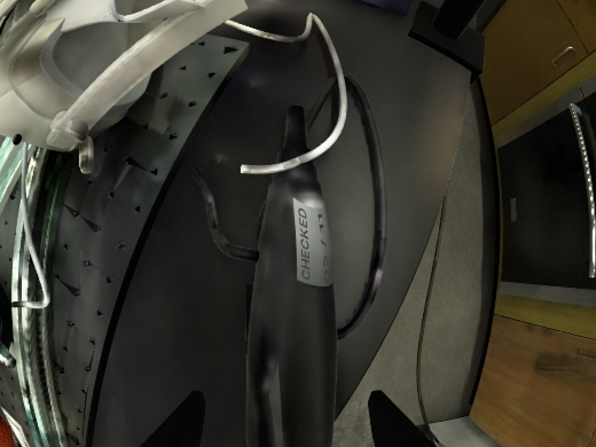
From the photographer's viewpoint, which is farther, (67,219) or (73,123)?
(67,219)

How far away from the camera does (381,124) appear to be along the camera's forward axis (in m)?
0.167

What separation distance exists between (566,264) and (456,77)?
725mm

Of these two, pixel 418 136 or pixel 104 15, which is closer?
pixel 104 15

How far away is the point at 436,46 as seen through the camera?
0.567 ft

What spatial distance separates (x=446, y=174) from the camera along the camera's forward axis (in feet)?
0.536

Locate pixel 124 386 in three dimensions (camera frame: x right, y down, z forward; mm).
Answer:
(-126, 120, 143)

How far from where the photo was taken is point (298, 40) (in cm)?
15.0

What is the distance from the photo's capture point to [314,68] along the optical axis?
17.1 cm

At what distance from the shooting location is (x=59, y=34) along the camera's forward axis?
0.068 meters

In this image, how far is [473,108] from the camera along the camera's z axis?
103.3 cm

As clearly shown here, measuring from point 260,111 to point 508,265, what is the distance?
98.7cm

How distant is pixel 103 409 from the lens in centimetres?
13.9

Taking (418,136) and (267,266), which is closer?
(267,266)

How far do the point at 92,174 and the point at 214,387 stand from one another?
6.65 inches

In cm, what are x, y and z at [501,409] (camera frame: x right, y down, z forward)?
(72.9, 63.9, 59.5)

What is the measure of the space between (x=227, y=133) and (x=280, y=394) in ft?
0.503
